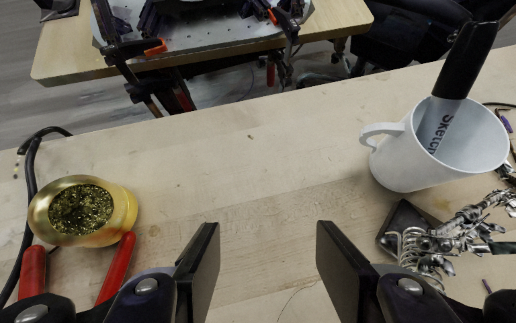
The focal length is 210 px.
Which of the soldering stand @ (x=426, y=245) and the marker @ (x=428, y=127) is closer to the fingertips?
=> The soldering stand
how far to the white mug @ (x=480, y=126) from the fingertips
=> 0.218 m
Tell me the sideways distance I'd have to cover to line up with the red handled pliers @ (x=29, y=264).
=> 0.228 m to the left
how far do the fingers have to go forward to get to the red handled pliers @ (x=29, y=264)
=> 0.101 m
Teleop check — nudging the hand 0.14 m forward, would it still be short of the surface at (x=388, y=96)?
=> Yes
